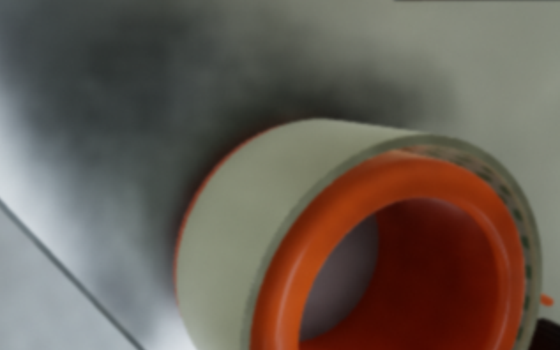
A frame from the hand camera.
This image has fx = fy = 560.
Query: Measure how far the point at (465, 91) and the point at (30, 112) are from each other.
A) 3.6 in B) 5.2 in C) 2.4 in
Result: B
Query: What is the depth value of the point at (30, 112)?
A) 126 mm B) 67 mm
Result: A
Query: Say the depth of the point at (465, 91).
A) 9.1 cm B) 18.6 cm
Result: B
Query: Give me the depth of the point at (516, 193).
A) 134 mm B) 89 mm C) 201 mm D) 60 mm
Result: A
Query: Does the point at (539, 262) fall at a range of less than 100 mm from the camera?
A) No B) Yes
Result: A
